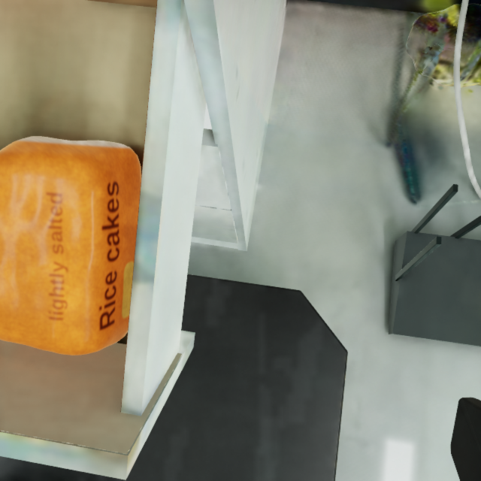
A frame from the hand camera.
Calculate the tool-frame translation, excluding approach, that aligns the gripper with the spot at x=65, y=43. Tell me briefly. It's 127 mm to the left and 90 mm up.
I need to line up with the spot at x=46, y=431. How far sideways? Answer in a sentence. Laterally, the spot at x=46, y=431 lies away from the gripper tips by 105 mm to the left.
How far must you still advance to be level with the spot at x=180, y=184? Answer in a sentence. In the pointing direction, the distance still to close between the jaws and the spot at x=180, y=184 is 226 mm.
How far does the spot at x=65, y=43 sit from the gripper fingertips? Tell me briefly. The spot at x=65, y=43 sits 343 mm from the gripper's fingertips.
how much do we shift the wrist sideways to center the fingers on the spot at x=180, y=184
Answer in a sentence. I need to move sideways to line up with the spot at x=180, y=184, and the move is 34 mm to the left.
